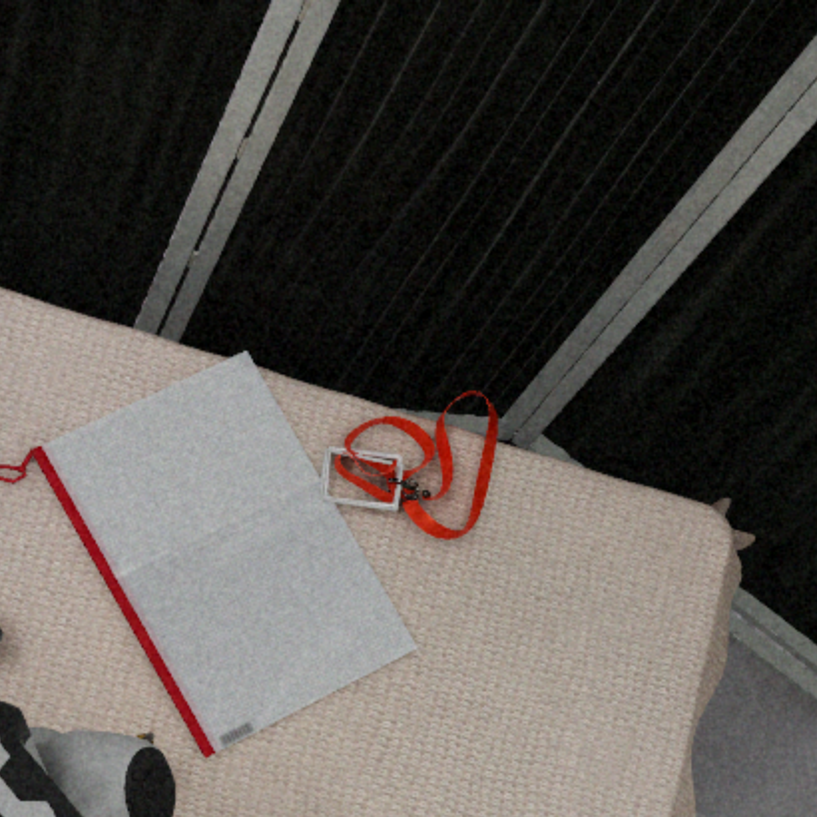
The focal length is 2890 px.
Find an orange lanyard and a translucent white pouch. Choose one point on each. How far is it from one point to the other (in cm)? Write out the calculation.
Orange lanyard: pixel (407, 491), depth ≈ 271.5 cm
Translucent white pouch: pixel (218, 533), depth ≈ 265.5 cm
Difference across the image ≈ 17.4 cm
Depth difference = 271.5 − 265.5 = 6.0 cm
Total distance = √(difference across the image² + depth difference²) = √(17.4² + 6.0²) = 18.4 cm
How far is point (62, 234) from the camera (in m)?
2.930
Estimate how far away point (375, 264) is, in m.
2.919
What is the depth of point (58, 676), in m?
2.596
